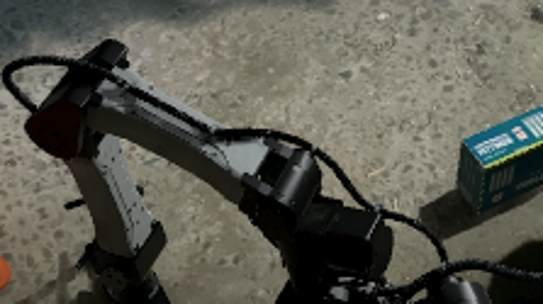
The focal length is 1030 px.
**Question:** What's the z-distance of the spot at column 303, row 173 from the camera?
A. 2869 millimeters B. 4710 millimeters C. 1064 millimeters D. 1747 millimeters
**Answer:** C.

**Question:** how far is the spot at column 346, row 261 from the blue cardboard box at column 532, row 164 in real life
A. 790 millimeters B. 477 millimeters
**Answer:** B.

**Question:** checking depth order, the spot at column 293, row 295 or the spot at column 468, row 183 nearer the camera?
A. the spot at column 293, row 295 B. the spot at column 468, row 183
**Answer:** A.

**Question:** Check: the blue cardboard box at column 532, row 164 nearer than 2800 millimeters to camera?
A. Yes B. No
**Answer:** A.

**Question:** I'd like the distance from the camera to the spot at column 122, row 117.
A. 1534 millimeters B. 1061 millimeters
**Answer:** B.

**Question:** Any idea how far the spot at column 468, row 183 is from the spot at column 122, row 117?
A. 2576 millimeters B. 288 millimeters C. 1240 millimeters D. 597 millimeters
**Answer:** D.

